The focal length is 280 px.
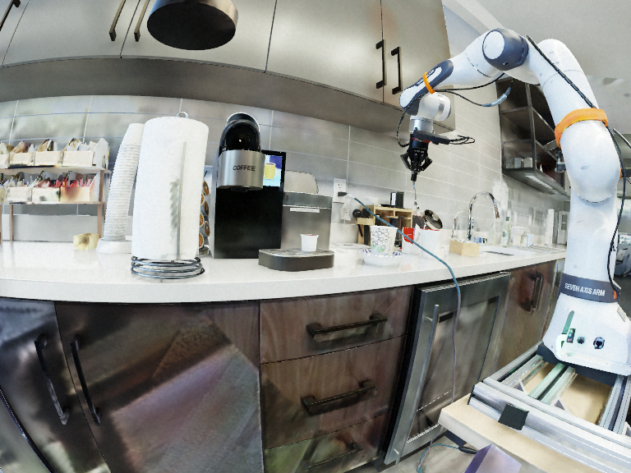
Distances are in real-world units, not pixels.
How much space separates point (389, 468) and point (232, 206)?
46.61 inches

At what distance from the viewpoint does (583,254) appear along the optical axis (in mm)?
333

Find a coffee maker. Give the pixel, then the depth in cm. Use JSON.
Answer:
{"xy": [249, 195], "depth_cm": 80.0}

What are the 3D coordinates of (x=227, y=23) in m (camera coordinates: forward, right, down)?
(0.090, -0.036, -0.088)

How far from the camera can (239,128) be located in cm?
74.7

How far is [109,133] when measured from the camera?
85.9 centimetres

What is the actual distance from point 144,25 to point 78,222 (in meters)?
0.744

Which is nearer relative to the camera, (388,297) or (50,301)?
(50,301)

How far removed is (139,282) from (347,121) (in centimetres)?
112.7

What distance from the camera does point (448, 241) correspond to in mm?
1717

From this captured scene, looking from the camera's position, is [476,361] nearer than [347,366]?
No

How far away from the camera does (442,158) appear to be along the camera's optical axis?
166.2 cm

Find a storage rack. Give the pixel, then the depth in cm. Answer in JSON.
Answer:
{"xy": [73, 160], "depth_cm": 63.8}

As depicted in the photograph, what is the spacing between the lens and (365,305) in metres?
0.713

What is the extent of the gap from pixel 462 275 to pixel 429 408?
1.686 feet

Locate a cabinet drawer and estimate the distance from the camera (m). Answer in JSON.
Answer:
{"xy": [338, 327], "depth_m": 0.643}

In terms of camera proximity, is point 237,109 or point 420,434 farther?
point 237,109

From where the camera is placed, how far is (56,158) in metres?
0.607

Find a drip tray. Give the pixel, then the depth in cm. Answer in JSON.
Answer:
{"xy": [298, 264], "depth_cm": 68.3}

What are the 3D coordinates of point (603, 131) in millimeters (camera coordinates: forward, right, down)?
(272, 478, -174)

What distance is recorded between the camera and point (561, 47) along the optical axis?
0.321 m
